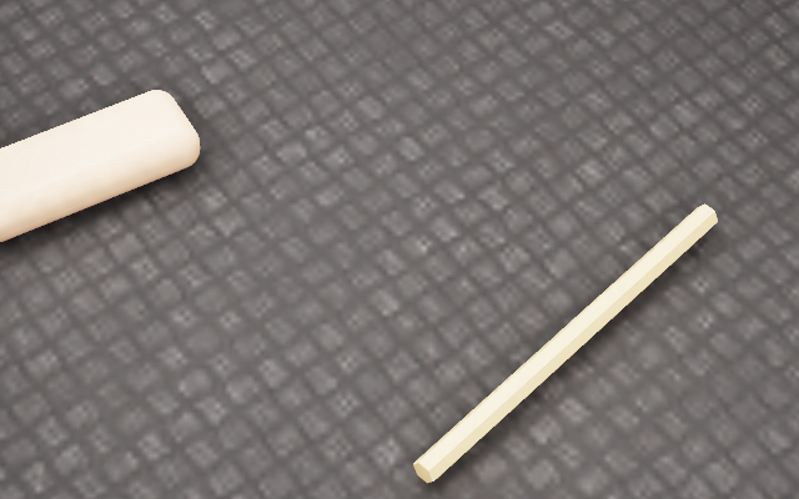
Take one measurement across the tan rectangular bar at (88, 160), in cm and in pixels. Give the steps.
True size ≈ 2.1 cm
Opposite edges: (72, 121), (104, 200)
Size in pixels = √((104 − 72)² + (200 − 121)²) = 85 px
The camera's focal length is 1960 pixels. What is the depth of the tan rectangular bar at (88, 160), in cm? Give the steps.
Depth = focal length × true size ÷ size in pixels = 1960 × 2.1 ÷ 85 = 48.4 cm
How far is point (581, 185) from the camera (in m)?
0.484
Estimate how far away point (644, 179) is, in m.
0.486
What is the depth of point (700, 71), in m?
0.509
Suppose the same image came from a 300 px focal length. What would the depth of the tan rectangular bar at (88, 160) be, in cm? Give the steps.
Depth = focal length × true size ÷ size in pixels = 300 × 2.1 ÷ 85 = 7.4 cm
